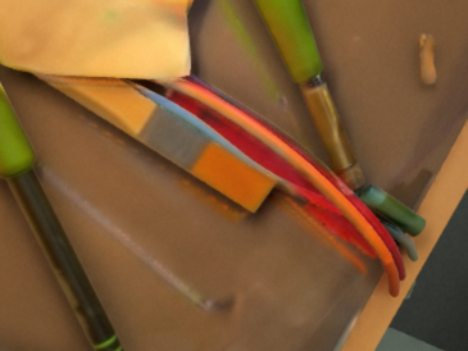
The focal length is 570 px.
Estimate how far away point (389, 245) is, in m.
0.183
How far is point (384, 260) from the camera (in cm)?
18.2
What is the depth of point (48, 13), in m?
0.160
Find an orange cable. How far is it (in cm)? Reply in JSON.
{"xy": [294, 160], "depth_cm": 16.7}
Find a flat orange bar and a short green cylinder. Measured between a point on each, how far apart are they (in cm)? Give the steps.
Flat orange bar: pixel (185, 144), depth ≈ 17.5 cm
Short green cylinder: pixel (410, 218), depth ≈ 18.1 cm
Gap across the image ≈ 7.4 cm
Depth gap = 18.1 - 17.5 = 0.6 cm
Straight-line distance = sqrt(gap across the image^2 + depth gap^2) = sqrt(7.4^2 + 0.6^2) = 7.4 cm
